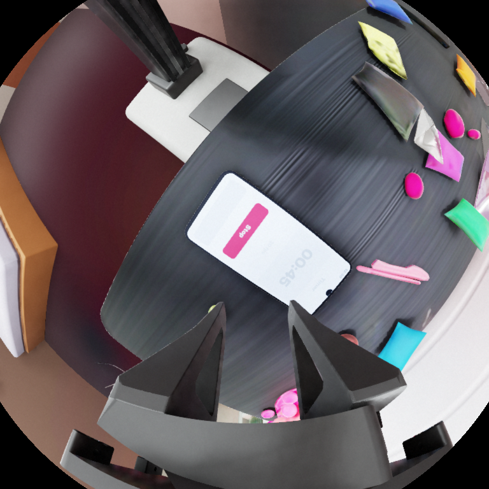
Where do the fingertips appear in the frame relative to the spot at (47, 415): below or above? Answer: above
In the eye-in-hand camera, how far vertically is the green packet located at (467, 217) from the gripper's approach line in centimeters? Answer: 5.8 up
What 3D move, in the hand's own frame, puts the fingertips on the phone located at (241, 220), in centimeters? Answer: 1.2 to the left, 3.2 up, 6.7 forward
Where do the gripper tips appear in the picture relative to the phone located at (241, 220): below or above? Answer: below
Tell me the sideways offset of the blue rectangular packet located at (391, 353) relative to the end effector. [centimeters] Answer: 17.3 to the right
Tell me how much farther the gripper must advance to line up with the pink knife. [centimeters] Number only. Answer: 6.2
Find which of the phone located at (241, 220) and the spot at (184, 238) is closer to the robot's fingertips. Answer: phone
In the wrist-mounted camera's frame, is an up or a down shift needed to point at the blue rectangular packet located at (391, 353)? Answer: down
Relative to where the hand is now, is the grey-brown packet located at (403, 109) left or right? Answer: right
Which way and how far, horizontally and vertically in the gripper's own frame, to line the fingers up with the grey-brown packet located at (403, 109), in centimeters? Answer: 14.0 to the right, 14.8 up
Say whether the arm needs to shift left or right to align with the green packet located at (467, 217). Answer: right
